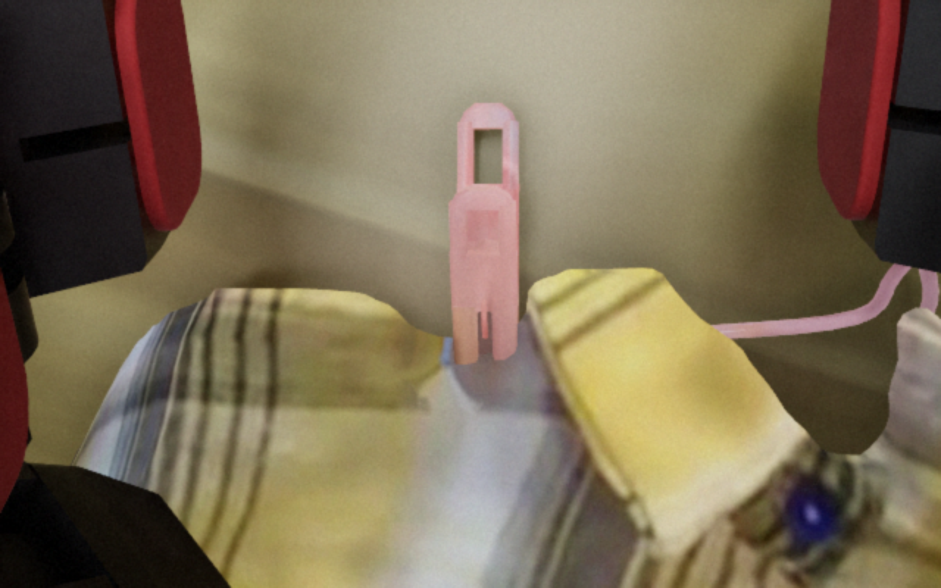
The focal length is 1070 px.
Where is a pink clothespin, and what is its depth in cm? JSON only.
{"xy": [496, 324], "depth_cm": 23.7}
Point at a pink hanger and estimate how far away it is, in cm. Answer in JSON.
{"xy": [825, 324], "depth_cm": 24.5}
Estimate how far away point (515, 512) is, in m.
0.24
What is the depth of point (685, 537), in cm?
23.8
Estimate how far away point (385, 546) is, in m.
0.25
